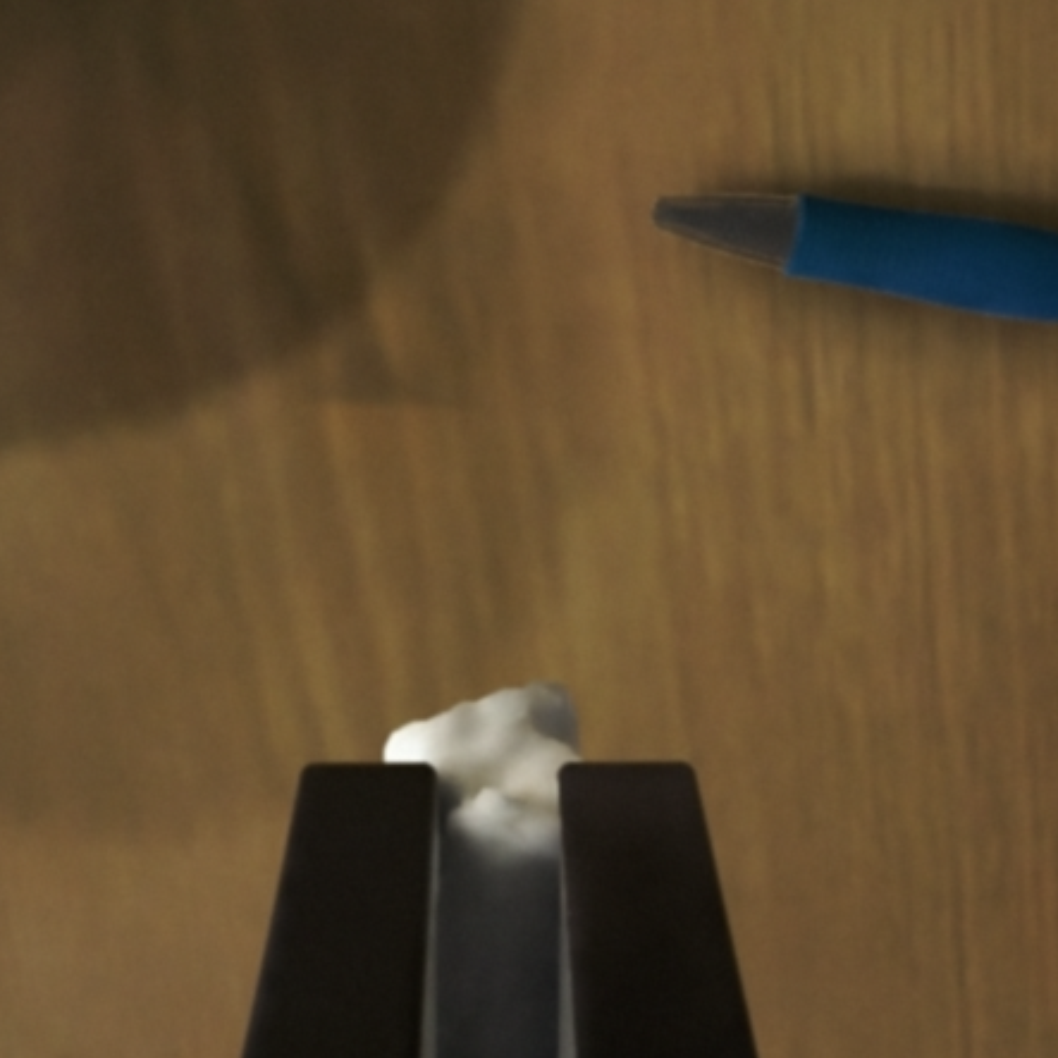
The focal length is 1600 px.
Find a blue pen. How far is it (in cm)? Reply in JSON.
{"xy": [966, 251], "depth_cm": 19.0}
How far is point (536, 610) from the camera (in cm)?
21.2
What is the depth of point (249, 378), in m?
0.205
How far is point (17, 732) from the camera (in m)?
0.215
